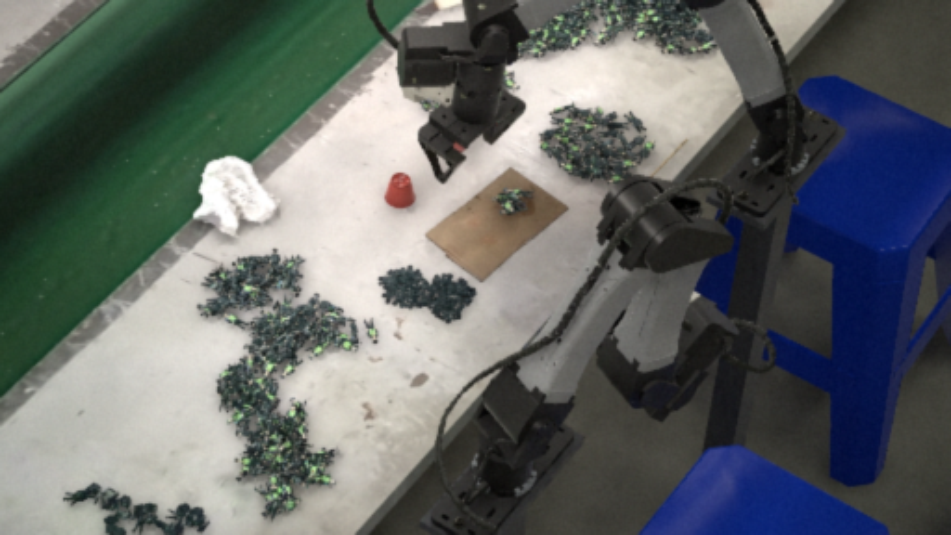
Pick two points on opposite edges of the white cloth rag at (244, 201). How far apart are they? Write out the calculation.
True size ~ 10.1 cm
Endpoints: (202, 182), (274, 215)
Size in the image = sqrt((274 - 202)**2 + (215 - 182)**2) = 79 px
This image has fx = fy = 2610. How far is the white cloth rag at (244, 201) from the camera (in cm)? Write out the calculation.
Depth = focal length * true size / size in the image = 2610 * 10.1 / 79 = 333.7 cm
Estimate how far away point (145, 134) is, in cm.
329.9
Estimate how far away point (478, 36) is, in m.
3.022
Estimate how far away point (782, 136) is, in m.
3.205
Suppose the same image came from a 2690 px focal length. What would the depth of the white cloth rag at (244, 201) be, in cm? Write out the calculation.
Depth = focal length * true size / size in the image = 2690 * 10.1 / 79 = 343.9 cm
